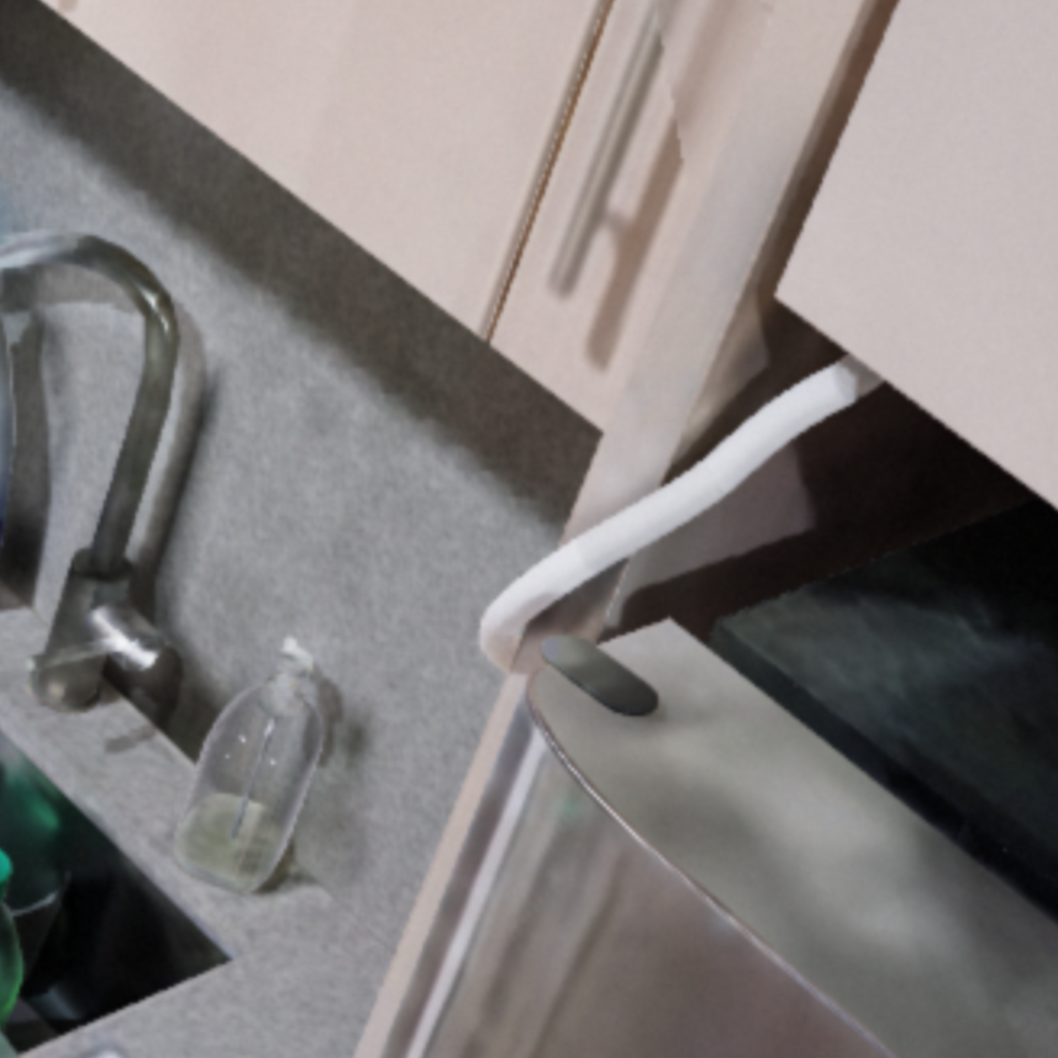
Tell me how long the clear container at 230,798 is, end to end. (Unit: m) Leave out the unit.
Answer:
0.18
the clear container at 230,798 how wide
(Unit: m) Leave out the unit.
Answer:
0.07
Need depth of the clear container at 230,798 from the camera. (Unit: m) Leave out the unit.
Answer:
1.56
